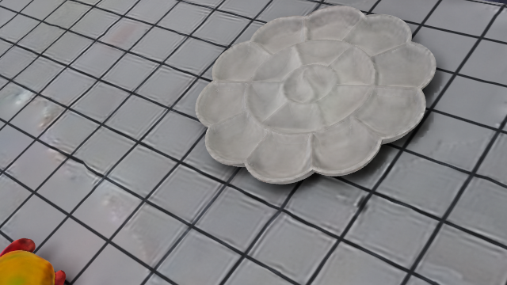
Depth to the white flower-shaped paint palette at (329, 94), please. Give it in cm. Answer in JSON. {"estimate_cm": 43.2}
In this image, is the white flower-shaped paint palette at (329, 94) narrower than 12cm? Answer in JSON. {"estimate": false}
